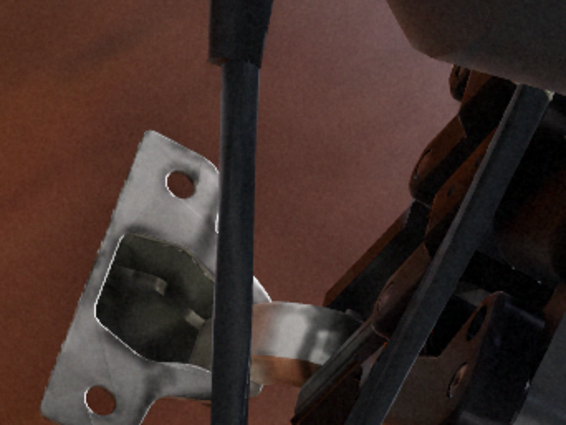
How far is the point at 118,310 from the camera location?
67.5 centimetres

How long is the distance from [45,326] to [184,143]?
54 mm

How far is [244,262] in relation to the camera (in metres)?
0.473

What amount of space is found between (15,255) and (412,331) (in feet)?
0.681

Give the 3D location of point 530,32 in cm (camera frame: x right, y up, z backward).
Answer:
(2.3, 1.7, -35.6)

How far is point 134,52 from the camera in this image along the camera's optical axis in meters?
0.737

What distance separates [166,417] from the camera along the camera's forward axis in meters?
0.698

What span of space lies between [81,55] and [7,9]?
17mm

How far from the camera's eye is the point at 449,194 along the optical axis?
0.601m

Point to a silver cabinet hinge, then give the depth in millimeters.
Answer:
[124, 339], 673 millimeters

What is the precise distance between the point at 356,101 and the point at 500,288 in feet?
0.507

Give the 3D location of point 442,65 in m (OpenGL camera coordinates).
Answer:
(0.032, 0.029, -0.770)

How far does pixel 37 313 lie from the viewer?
2.287 ft

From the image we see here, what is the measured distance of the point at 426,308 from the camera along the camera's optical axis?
0.504 m

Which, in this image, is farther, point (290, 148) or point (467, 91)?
point (290, 148)

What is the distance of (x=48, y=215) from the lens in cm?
70.9
